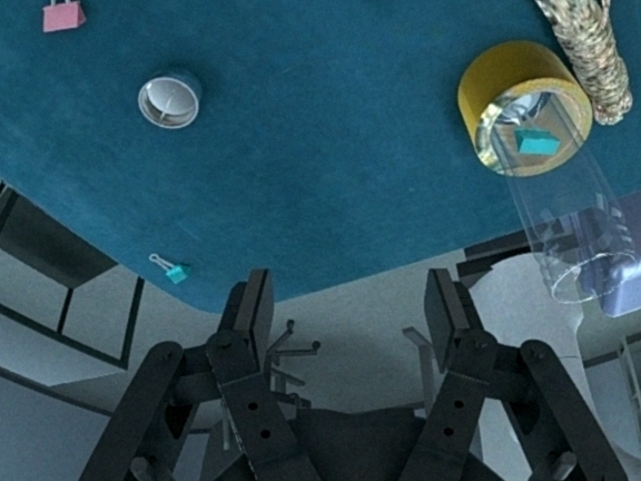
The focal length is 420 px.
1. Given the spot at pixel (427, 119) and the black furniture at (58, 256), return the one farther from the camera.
black furniture at (58, 256)
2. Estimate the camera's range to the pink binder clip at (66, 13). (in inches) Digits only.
9.5
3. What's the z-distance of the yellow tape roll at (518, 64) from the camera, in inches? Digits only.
10.2
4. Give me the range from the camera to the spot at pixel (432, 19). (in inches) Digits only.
10.6
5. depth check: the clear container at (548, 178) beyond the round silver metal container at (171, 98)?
no
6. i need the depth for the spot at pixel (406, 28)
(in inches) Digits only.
10.9
